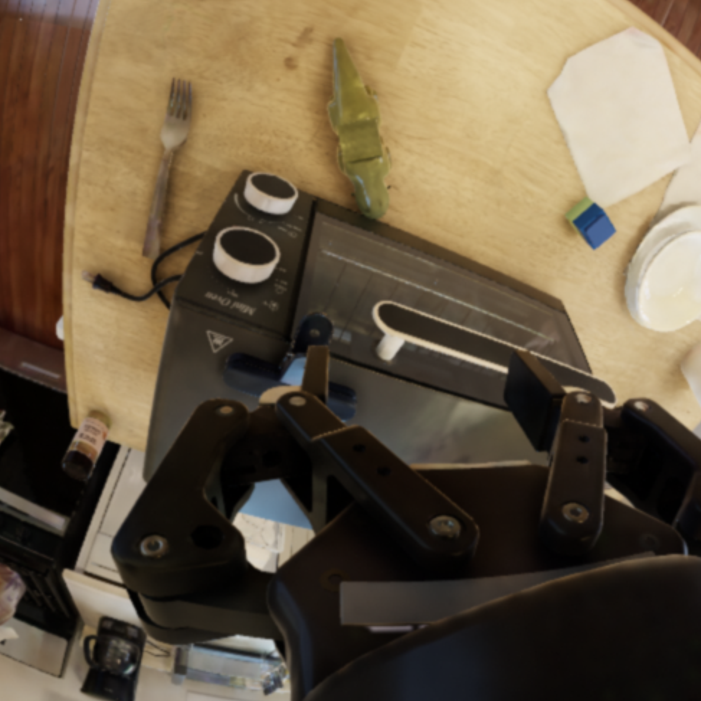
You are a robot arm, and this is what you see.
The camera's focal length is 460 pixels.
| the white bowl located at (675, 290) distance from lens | 469 millimeters |
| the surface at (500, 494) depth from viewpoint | 90 millimeters |
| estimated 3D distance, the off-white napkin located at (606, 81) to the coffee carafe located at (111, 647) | 1922 millimeters |
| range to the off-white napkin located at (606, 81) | 332 millimeters |
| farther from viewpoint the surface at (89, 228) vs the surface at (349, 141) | the surface at (89, 228) |
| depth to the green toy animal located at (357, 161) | 341 millimeters |
